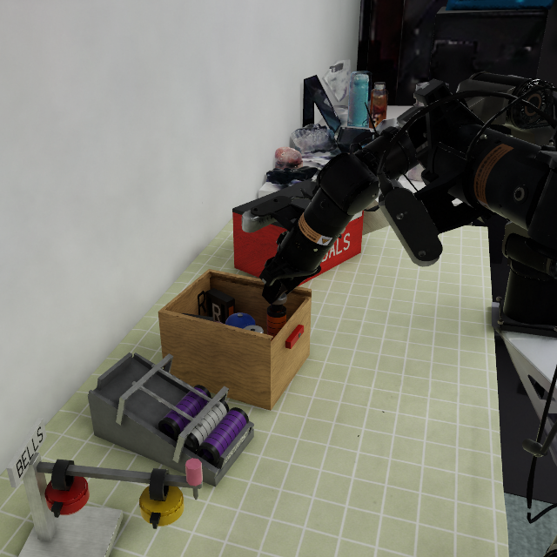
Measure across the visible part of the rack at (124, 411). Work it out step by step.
True size ~ 10.9 cm
Opposite edges: (151, 459), (184, 382)
Size in the image = sqrt((184 - 151)**2 + (459 - 382)**2) = 84 px
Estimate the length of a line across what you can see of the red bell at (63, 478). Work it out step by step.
True size ~ 5.8 cm
Opposite edges: (59, 459), (71, 514)
Size in the image = sqrt((71 - 59)**2 + (514 - 459)**2) = 56 px
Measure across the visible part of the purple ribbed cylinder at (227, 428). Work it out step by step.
True size ~ 8.6 cm
Opposite edges: (204, 459), (242, 409)
Size in the image = sqrt((242 - 204)**2 + (459 - 409)**2) = 63 px
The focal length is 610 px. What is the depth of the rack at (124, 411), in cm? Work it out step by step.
Depth = focal length * true size / size in the image = 610 * 10.9 / 84 = 79.2 cm
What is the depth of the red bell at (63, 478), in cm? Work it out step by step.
Depth = focal length * true size / size in the image = 610 * 5.8 / 56 = 63.2 cm
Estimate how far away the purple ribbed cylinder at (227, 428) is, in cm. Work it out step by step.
Depth = focal length * true size / size in the image = 610 * 8.6 / 63 = 83.3 cm
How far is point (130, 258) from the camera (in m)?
1.06
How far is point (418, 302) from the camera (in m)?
1.13
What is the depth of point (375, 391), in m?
0.90
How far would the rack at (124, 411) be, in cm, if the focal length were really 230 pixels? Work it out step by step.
Depth = focal length * true size / size in the image = 230 * 10.9 / 84 = 29.8 cm
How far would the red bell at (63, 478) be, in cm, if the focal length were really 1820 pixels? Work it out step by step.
Depth = focal length * true size / size in the image = 1820 * 5.8 / 56 = 188.5 cm
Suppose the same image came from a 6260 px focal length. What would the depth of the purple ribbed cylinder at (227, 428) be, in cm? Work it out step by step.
Depth = focal length * true size / size in the image = 6260 * 8.6 / 63 = 854.5 cm
